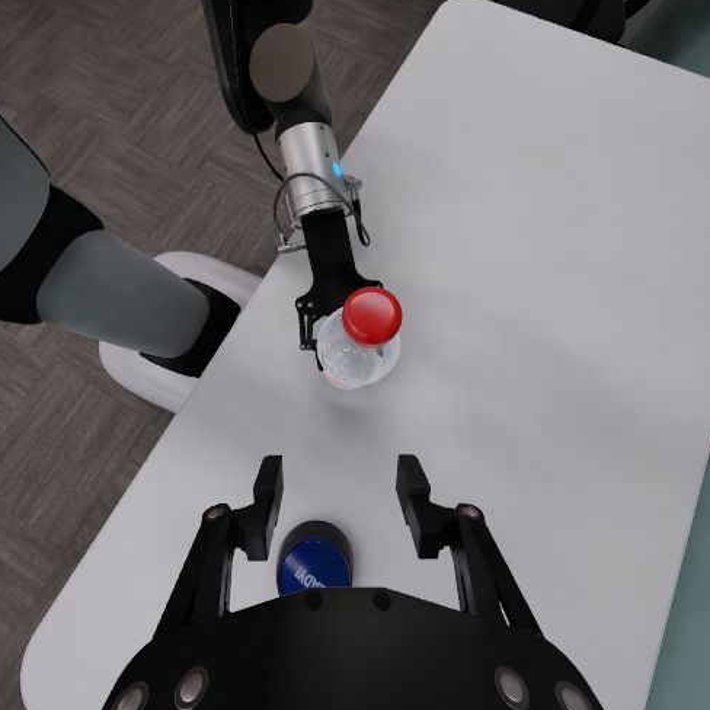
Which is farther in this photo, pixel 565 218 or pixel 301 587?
pixel 565 218

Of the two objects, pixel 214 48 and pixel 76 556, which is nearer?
pixel 214 48

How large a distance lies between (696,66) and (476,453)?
1264mm

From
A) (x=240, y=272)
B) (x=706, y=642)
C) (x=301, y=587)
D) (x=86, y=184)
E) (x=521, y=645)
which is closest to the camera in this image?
(x=521, y=645)

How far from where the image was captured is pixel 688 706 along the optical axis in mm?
334

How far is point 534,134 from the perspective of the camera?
1.460 ft

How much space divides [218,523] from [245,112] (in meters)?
0.32

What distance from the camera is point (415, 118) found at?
17.05 inches

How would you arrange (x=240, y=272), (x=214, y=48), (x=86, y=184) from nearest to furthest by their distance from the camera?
(x=214, y=48)
(x=240, y=272)
(x=86, y=184)

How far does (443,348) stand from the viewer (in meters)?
0.39

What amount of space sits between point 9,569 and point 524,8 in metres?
2.52

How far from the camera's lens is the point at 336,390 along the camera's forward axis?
0.37m

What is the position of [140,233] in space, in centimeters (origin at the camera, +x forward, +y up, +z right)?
(112.1, 56.1, -97.6)

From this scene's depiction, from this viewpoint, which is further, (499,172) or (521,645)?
(499,172)

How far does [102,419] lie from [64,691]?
991 mm

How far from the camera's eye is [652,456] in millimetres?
394

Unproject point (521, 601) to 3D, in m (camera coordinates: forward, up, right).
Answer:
(0.079, -0.058, 0.039)

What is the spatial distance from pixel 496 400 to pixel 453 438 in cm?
7.5

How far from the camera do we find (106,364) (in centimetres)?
79.7

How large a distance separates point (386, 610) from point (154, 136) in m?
1.88

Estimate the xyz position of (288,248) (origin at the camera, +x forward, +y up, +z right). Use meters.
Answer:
(0.268, 0.112, -0.071)

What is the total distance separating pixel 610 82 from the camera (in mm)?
470

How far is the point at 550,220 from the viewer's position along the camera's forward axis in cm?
42.7
